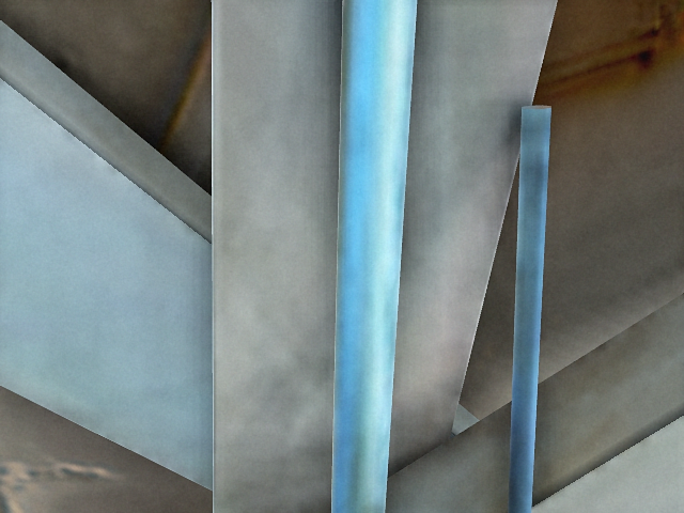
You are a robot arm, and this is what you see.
> Judging by depth only, is the light blue rod located at (374,211) nearer to the viewer than the spot at (654,340)?
yes
> Judging by depth only, is the spot at (587,319) nearer to the viewer than the spot at (545,501)?
no
> Judging by depth only, is the spot at (431,74) nearer to the viewer than the spot at (123,65)?
yes
> camera to the spot at (148,109) distance pls
Measure in cm. Leave out the unit.
11.5
> what is distance of the spot at (611,58) to the camera
Measure in cm. Leave out the unit.
12.0
